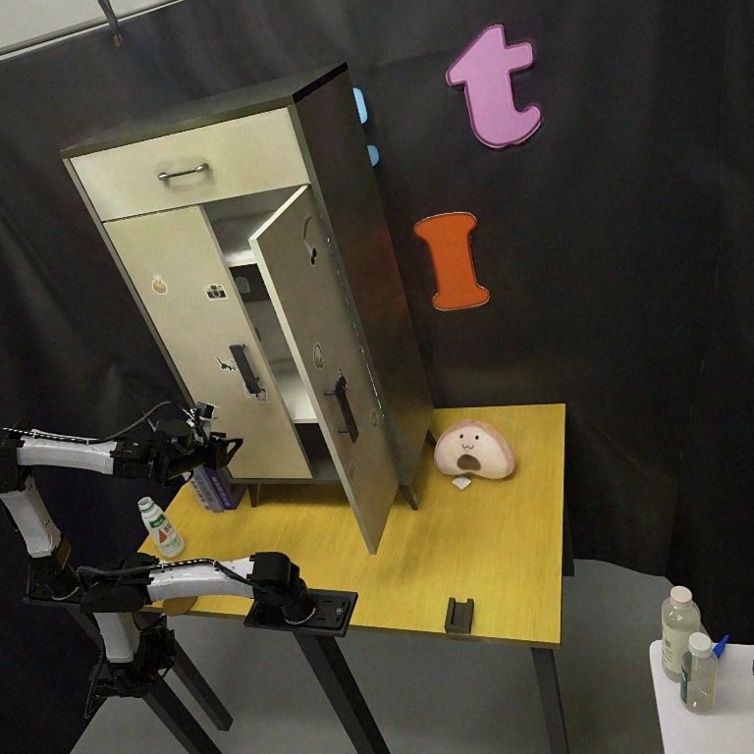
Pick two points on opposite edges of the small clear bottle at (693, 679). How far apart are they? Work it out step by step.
Real size: about 5.6 cm
Opposite edges: (680, 679), (715, 679)
Size in pixels = 715 - 680 = 35 px
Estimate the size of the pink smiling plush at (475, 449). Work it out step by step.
Real size: about 21.5 cm
Opposite edges: (435, 461), (508, 441)
Size in pixels = sqrt((508 - 435)^2 + (461 - 441)^2) = 76 px
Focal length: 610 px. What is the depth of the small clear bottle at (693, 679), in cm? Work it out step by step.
Depth = focal length * real size / size in pixels = 610 * 5.6 / 35 = 97.6 cm
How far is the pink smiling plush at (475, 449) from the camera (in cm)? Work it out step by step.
Depth = focal length * real size / size in pixels = 610 * 21.5 / 76 = 172.6 cm
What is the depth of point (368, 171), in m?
1.413
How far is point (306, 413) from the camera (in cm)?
158.5
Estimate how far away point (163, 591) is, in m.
1.155
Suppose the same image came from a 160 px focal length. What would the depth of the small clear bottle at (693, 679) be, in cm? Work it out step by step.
Depth = focal length * real size / size in pixels = 160 * 5.6 / 35 = 25.6 cm
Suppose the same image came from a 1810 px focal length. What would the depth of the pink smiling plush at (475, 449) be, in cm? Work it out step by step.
Depth = focal length * real size / size in pixels = 1810 * 21.5 / 76 = 512.0 cm
